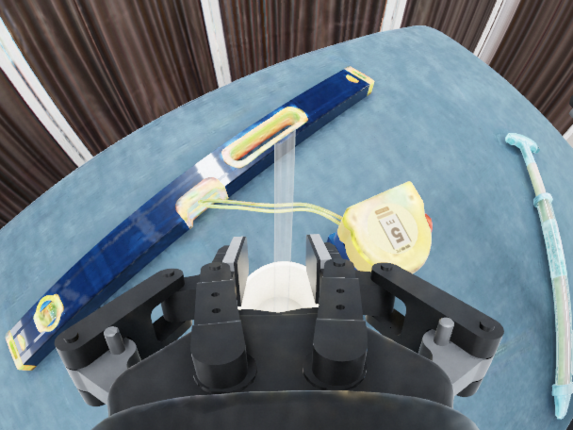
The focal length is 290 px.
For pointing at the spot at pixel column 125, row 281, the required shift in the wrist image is down.
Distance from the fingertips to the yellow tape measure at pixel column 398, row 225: 3.9 inches.
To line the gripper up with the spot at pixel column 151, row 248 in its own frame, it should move 4.8 inches left and 1.5 inches down.
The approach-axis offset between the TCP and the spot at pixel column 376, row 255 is 1.3 inches.
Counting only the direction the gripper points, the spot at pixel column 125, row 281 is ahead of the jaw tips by 3.9 inches.
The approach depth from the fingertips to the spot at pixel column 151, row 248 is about 4.2 inches.
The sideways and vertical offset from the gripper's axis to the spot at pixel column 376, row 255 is 2.7 inches right and 0.5 inches down.
